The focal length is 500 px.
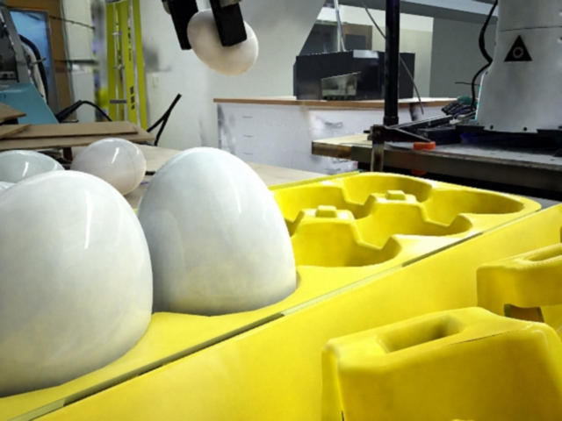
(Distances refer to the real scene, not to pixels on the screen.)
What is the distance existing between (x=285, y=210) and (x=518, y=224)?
10.4 cm

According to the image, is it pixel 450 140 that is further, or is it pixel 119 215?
pixel 450 140

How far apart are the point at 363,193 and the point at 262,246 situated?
0.561ft

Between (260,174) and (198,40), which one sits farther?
(260,174)

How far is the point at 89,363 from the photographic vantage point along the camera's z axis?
9.4cm

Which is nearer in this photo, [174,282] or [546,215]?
[174,282]

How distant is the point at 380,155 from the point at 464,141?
0.14 m

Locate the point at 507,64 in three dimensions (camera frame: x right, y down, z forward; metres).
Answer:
(0.322, -0.208, 0.708)

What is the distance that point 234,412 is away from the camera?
94mm

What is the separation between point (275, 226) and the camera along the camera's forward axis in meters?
0.13

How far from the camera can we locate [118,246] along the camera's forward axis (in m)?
0.10

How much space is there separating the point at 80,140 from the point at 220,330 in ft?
1.72

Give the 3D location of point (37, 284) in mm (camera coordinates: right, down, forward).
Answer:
(-44, 13, 89)

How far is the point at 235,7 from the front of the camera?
0.36m

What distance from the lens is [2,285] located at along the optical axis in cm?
8.8

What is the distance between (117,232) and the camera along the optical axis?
0.332ft

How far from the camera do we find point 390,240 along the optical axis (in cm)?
17.6

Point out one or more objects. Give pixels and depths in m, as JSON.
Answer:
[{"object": "small cardboard sheet", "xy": [4, 132], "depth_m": 0.561}]
